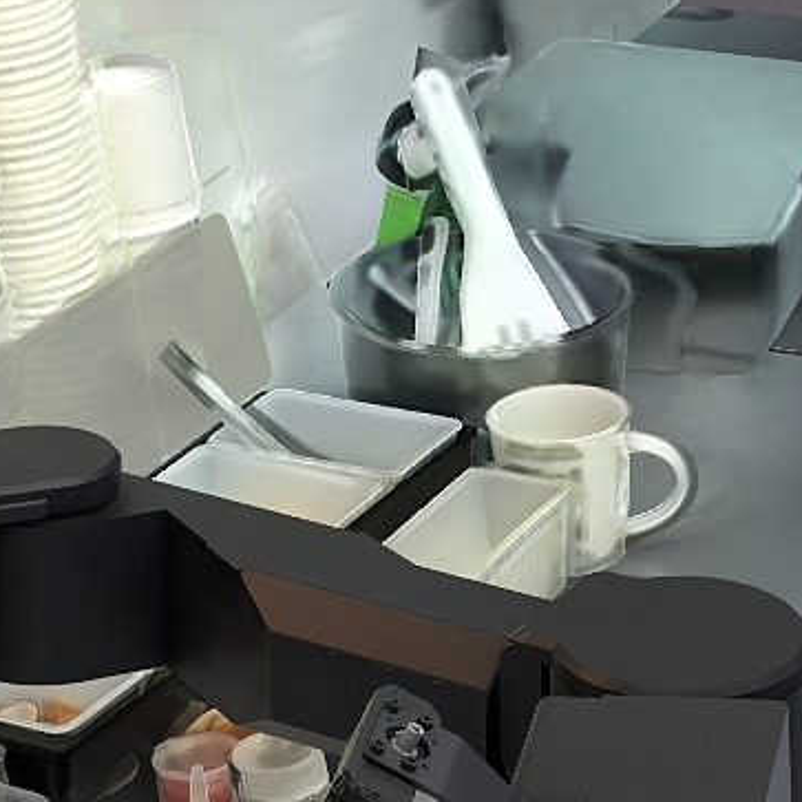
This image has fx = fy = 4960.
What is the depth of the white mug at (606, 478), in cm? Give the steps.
Physical size ≈ 11.4 cm
Endpoints: (547, 384), (642, 536)
Size in pixels = √((642 − 547)² + (536 − 384)²) = 179 px
Depth = focal length × physical size / size in pixels = 4960 × 11.4 / 179 = 315.9 cm
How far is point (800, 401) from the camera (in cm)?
331.8
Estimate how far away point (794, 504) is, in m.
3.172
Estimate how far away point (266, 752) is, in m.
2.588
